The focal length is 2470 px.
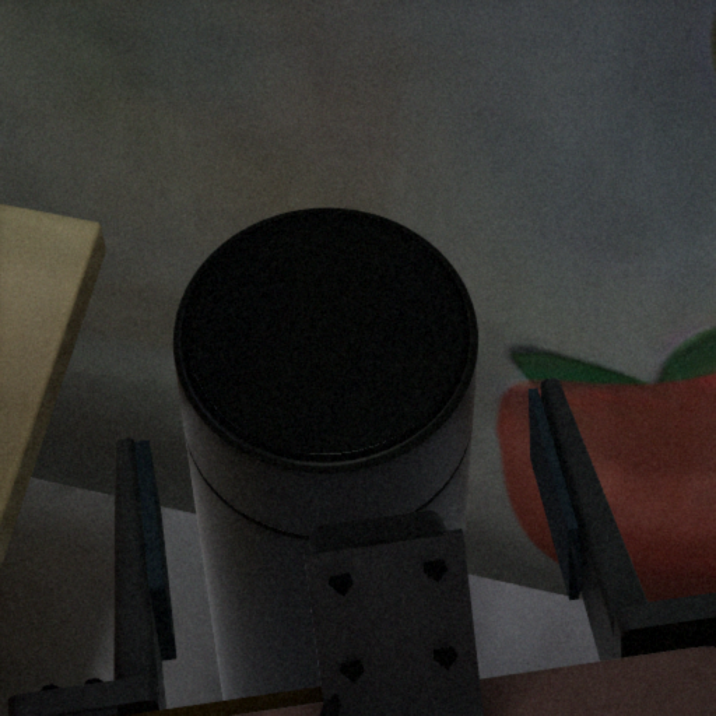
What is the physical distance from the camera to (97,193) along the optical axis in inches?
26.36

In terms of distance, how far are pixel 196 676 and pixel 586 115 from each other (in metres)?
0.232

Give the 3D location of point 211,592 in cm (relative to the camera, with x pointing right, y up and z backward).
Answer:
(-3.5, -5.7, -60.0)

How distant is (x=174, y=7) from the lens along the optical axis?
1.939 ft

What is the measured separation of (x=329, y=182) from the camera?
25.13 inches

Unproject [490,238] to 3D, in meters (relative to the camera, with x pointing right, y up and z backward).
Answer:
(0.034, 0.031, -0.633)

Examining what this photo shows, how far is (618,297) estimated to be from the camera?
63.0 centimetres

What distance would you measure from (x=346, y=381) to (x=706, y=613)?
0.098 meters

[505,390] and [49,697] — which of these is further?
[505,390]

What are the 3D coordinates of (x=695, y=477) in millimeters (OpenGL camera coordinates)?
(97, -34, -712)

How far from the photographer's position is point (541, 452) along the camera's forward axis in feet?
1.656

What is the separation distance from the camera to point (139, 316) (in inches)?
28.42

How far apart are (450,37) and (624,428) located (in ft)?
0.528

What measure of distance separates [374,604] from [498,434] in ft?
1.032

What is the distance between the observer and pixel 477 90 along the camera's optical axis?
0.583 m

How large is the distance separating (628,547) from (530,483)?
0.037 metres

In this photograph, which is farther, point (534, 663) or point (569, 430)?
point (534, 663)

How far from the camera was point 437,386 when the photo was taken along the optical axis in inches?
20.04

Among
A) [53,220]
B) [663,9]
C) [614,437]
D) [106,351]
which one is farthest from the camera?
[106,351]

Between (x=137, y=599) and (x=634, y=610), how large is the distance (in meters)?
0.095

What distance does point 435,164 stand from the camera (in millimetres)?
616

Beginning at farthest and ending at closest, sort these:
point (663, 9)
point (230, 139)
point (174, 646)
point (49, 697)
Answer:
point (230, 139)
point (663, 9)
point (174, 646)
point (49, 697)
